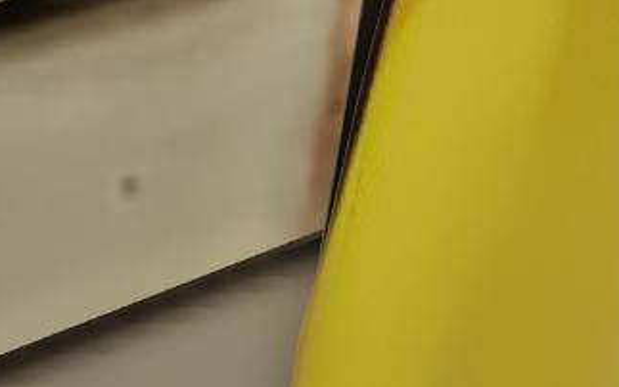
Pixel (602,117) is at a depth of 6.2 cm.
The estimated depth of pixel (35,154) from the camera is 11.0 cm.
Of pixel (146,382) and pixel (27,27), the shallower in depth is pixel (146,382).
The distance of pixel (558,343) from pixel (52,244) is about 7.4 cm.
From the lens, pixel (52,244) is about 10.3 cm away.
